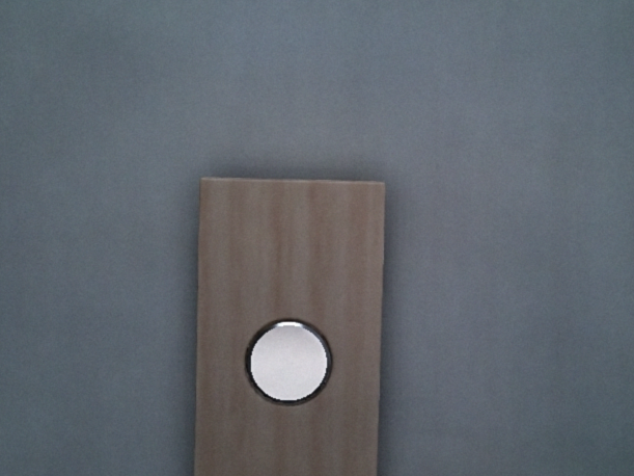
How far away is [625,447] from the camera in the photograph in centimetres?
10.1

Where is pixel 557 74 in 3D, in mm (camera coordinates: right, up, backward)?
(24, 17, -98)

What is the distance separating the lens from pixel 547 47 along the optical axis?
3.83 inches

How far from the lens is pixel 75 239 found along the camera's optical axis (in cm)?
9.6

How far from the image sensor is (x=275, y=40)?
96 mm

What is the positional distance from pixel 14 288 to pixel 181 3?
3.3 centimetres

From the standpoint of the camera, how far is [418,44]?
96 mm

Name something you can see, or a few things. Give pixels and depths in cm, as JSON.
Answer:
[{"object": "wooden stick", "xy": [256, 368], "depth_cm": 9.0}]

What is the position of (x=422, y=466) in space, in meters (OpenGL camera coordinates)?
(0.011, -0.024, -0.100)

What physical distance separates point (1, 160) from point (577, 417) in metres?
0.06

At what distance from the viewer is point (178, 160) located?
0.314ft

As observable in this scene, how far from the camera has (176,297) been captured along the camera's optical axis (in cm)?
9.7

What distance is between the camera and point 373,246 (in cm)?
9.0

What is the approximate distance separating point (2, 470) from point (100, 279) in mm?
22
